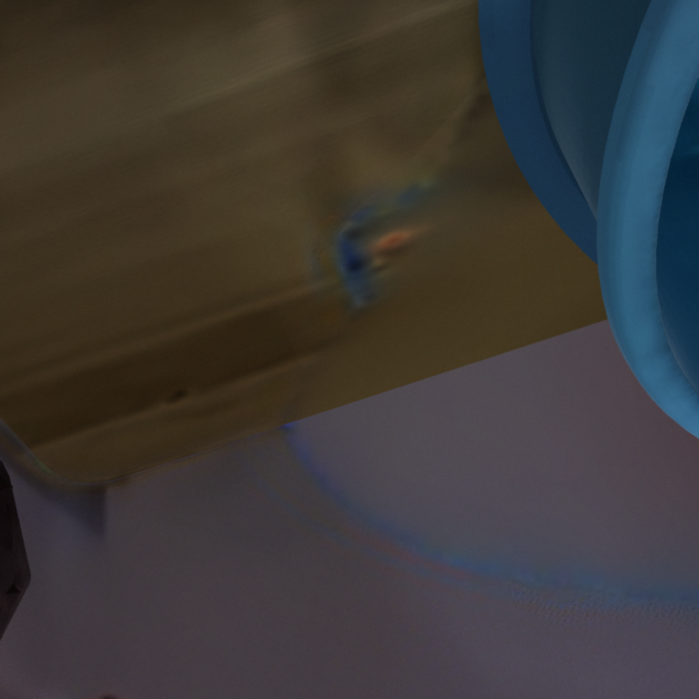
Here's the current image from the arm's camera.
**After going 20 cm forward, am I still short of the point at <520, 55>?
A: Yes
B: No**
B

**How big is the sideways gap from the hand to the point at <527, 100>, and which way?
A: left 4.2 cm
B: right 4.2 cm**
B

**Compute the distance along the gripper's forward axis from the finger tips to the point at <527, 100>.
A: 13.9 cm
B: 21.7 cm**
A

